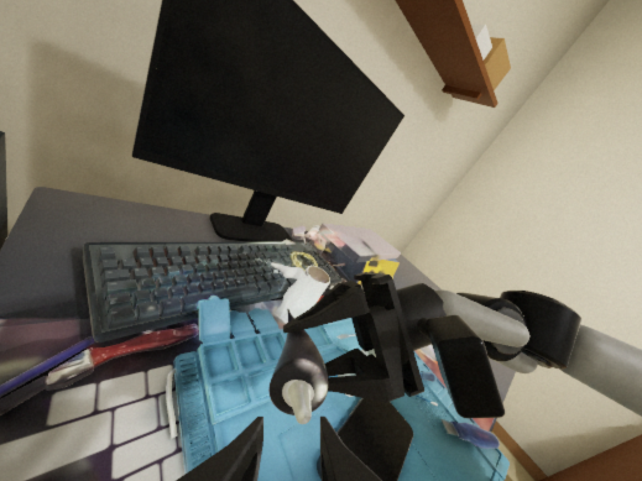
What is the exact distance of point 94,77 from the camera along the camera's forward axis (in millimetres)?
499

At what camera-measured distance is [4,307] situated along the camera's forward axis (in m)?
0.216

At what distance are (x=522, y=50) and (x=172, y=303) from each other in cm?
197.4

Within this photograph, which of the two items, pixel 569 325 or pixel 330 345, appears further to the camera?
pixel 330 345

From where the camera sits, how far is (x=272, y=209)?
1035 millimetres

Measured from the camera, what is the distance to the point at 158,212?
0.459 metres

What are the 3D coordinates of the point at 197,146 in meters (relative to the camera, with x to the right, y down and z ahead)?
(-0.228, -0.171, 0.398)

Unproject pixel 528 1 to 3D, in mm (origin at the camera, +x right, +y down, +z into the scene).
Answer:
(952, -1112, 1098)

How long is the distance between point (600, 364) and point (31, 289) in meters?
0.585

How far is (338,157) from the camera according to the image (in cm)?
59.4

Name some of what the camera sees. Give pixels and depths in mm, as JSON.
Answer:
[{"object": "black glue tube", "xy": [290, 369], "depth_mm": 148}, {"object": "red handled brush", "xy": [157, 341], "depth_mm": 256}, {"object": "monitor", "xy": [256, 120], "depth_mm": 427}, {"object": "dark grey keyboard", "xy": [116, 297], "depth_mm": 244}]

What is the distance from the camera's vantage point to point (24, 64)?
1.424 feet

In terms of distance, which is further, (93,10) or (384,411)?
(93,10)

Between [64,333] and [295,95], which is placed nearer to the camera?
[64,333]

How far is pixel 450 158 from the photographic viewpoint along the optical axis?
5.250 feet

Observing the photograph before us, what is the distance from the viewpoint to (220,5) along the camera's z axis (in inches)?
12.05

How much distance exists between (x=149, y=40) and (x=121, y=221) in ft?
1.534

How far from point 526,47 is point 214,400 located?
6.650 feet
